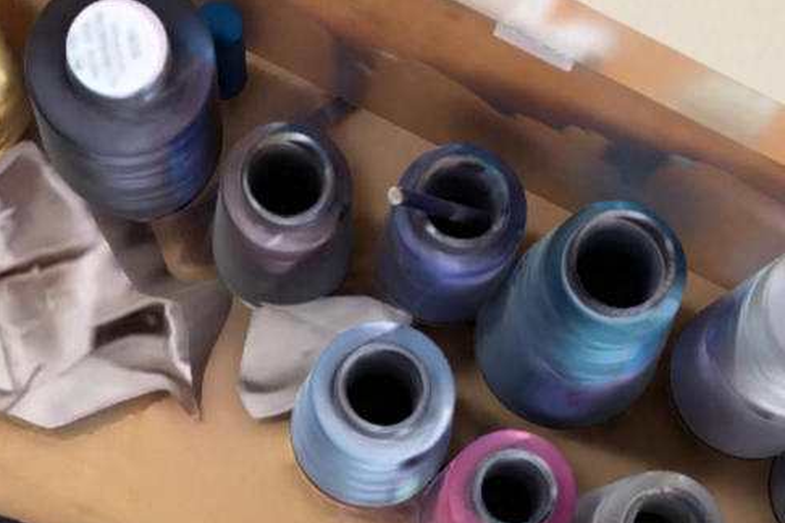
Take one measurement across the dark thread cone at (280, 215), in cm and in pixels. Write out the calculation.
Real span ~ 4.9 cm
Edge pixels: (215, 215), (353, 215)
Span in the image = 353 - 215 = 138 px
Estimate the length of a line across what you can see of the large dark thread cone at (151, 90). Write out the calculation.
Real span ~ 6.1 cm
Edge pixels: (37, 119), (216, 74)
Span in the image = sqrt((216 - 37)**2 + (119 - 74)**2) = 185 px
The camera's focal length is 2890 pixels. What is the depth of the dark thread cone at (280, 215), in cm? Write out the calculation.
Depth = focal length * real span / span in the image = 2890 * 4.9 / 138 = 102.6 cm
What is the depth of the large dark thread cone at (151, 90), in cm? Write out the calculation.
Depth = focal length * real span / span in the image = 2890 * 6.1 / 185 = 95.3 cm
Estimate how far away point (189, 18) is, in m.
0.960
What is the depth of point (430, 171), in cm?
95.6
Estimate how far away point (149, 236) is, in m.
1.069
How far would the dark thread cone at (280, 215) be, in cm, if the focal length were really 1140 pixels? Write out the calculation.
Depth = focal length * real span / span in the image = 1140 * 4.9 / 138 = 40.5 cm
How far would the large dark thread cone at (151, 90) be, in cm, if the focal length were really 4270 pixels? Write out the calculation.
Depth = focal length * real span / span in the image = 4270 * 6.1 / 185 = 140.8 cm
